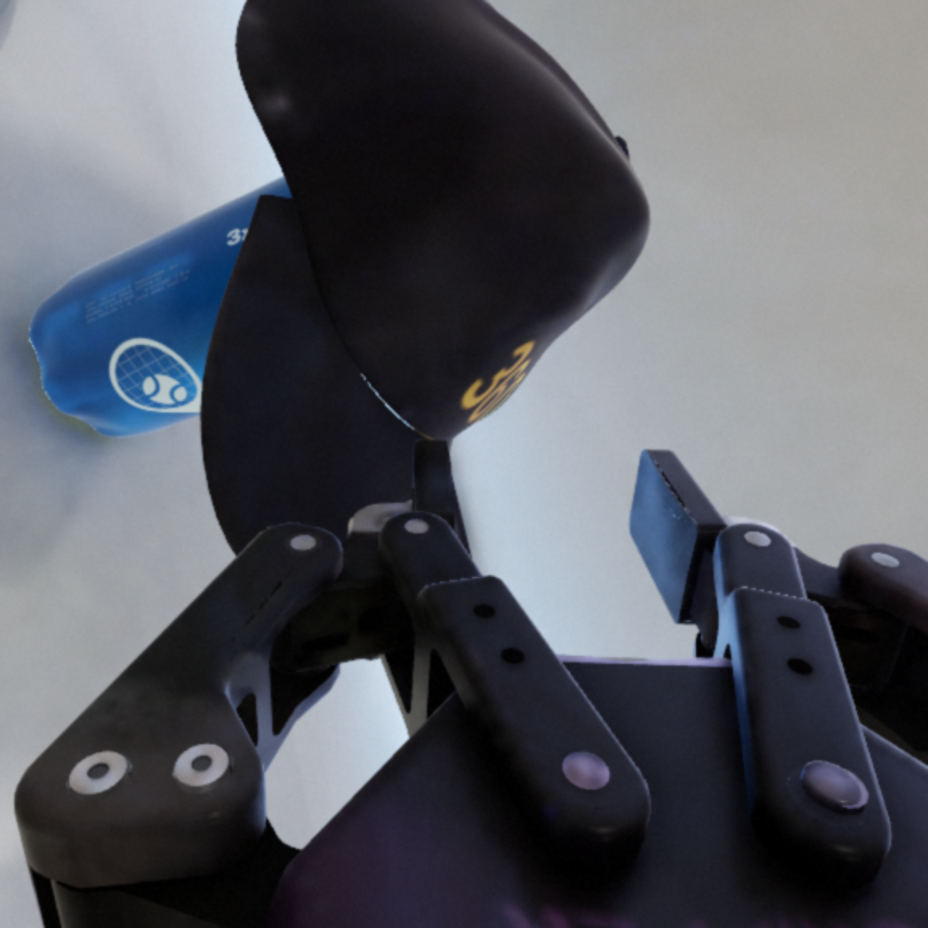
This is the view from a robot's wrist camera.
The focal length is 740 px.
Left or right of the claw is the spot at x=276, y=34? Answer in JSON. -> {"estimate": "left"}
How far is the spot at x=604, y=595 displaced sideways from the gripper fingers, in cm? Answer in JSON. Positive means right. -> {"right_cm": 10}
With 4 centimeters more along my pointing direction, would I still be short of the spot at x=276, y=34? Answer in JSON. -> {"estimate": true}
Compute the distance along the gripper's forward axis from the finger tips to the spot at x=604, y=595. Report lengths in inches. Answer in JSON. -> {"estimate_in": 11}
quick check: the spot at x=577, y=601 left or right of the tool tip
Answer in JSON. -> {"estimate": "right"}
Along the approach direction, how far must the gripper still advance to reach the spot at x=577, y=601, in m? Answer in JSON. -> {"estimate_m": 0.29}
